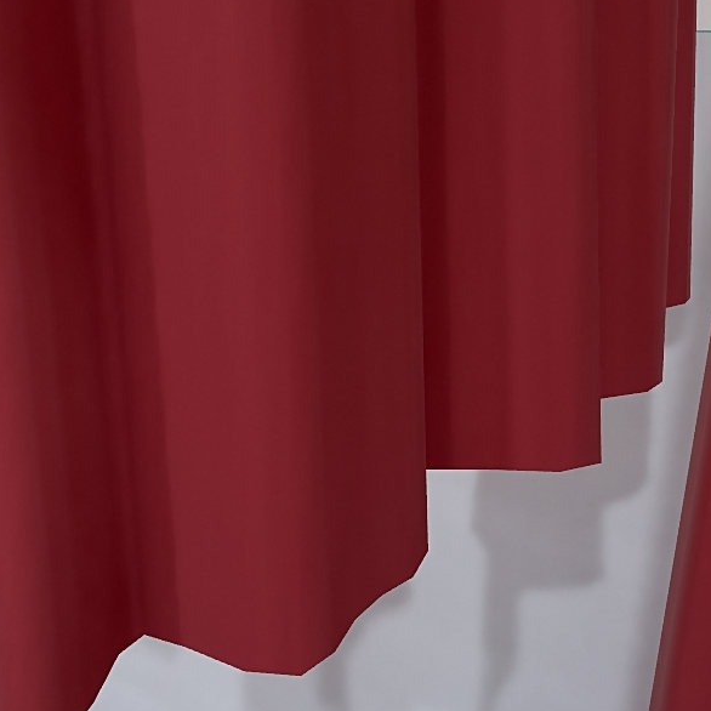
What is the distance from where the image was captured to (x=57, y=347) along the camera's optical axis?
20.9cm

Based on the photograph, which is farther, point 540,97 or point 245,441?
point 540,97

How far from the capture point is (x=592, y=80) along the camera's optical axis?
296 millimetres

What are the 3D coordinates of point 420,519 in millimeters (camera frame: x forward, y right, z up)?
(282, 18, -45)

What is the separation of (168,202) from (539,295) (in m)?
0.137

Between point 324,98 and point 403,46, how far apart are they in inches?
1.39

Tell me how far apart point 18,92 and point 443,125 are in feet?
0.459

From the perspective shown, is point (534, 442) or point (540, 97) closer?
point (540, 97)

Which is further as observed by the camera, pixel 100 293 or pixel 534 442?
pixel 534 442

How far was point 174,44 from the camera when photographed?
0.205 meters

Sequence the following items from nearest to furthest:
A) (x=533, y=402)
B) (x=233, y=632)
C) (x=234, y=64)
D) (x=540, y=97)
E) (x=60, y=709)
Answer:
(x=234, y=64), (x=60, y=709), (x=233, y=632), (x=540, y=97), (x=533, y=402)

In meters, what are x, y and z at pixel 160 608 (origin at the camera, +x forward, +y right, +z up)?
(0.254, -0.048, -0.062)

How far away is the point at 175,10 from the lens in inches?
7.95

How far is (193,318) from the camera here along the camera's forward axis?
0.731ft

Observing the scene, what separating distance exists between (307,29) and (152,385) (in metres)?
0.087

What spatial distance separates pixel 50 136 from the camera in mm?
201

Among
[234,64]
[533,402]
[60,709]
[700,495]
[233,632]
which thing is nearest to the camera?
[700,495]

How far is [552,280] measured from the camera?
1.021 ft

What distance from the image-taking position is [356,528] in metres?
0.257

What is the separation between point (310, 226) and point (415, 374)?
66mm

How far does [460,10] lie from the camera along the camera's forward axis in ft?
0.931

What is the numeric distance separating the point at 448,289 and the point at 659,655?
17.5cm

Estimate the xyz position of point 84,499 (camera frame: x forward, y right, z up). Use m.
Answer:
(0.226, -0.060, -0.032)
